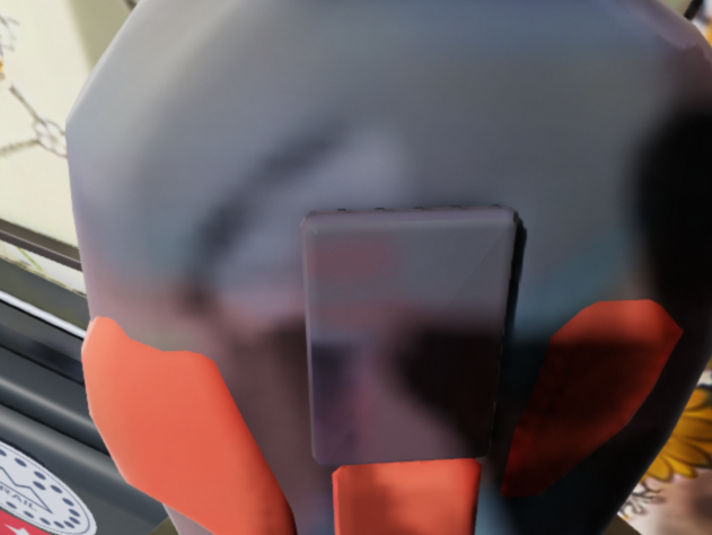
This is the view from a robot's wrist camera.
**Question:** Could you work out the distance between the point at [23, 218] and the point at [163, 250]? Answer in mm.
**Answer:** 289 mm.

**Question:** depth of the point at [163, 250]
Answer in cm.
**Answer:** 4.9 cm.

